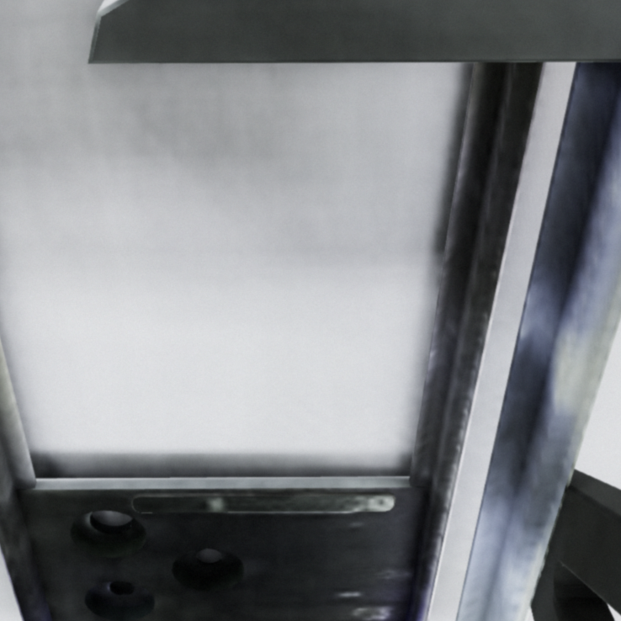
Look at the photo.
Input: Along the viewing direction, how far away is the spot at (230, 326), in millimeters? Return JSON.
Output: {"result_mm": 133}
Input: Estimate the distance that separates the spot at (401, 545) and the spot at (578, 140). Answer in millimeters. Return JSON.
Output: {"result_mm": 110}
Input: Distance, the spot at (368, 240) to the spot at (390, 467), in millimeters? Return JSON.
Output: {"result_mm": 53}
Input: If you stretched a string from the spot at (545, 464) straight to the spot at (87, 245), how long would it be, in millimeters? Return JSON.
Output: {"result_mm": 73}
Input: Work out how far the spot at (368, 240) is from the camera's viewpoint. Answer in millimeters. Return JSON.
Output: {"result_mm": 122}
Input: Is the spot at (390, 467) in front of the spot at (87, 245), as seen from the camera? Return JSON.
Output: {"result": false}
Input: How much distance separates the camera from the spot at (401, 545), in millimeters? Return JSON.
Output: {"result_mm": 163}
Input: Guess how far the spot at (578, 140) is from the lens. Answer in millimeters. Return JSON.
Output: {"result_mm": 73}
